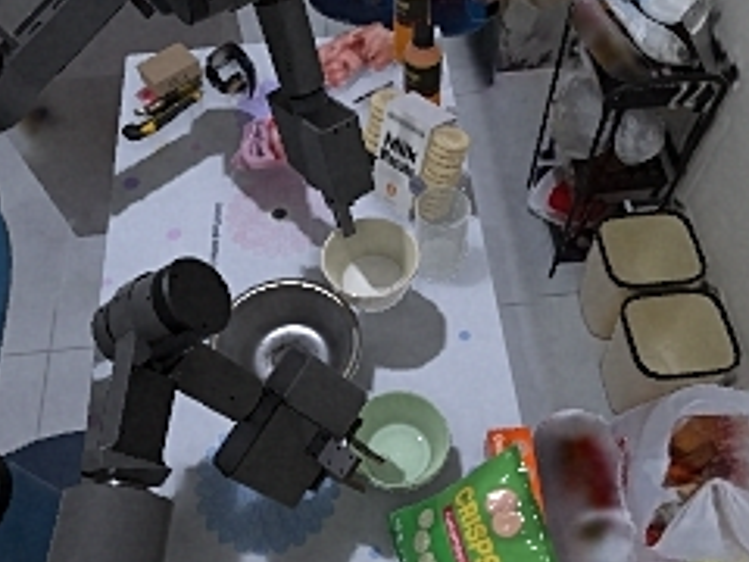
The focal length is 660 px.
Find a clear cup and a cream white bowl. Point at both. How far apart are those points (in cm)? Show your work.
Clear cup: pixel (438, 251), depth ≈ 86.2 cm
Cream white bowl: pixel (382, 251), depth ≈ 82.6 cm
Offset in the image plane ≈ 7.3 cm
Depth offset = 86.2 − 82.6 = 3.6 cm
Distance = √(offset in the image plane² + depth offset²) = √(7.3² + 3.6²) = 8.1 cm
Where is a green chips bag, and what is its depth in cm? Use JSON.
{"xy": [432, 547], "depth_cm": 69.8}
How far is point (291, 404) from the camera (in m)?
0.608
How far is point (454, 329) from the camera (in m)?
0.889
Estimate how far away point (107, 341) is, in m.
0.503
